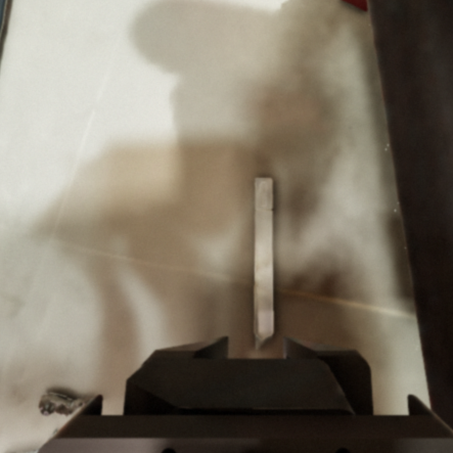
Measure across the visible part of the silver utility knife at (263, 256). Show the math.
Real size ≈ 16.3 cm
Endpoints: (263, 177), (263, 343)
Size in pixels = 343 − 177 = 166 px
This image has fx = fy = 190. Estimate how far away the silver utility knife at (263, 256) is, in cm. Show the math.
Depth = focal length × real size / size in pixels = 190 × 16.3 / 166 = 18.7 cm
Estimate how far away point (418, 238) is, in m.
0.123
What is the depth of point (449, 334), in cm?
10.6
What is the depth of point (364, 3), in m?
0.238
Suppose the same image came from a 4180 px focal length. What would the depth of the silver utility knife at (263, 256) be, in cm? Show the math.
Depth = focal length × real size / size in pixels = 4180 × 16.3 / 166 = 410.4 cm
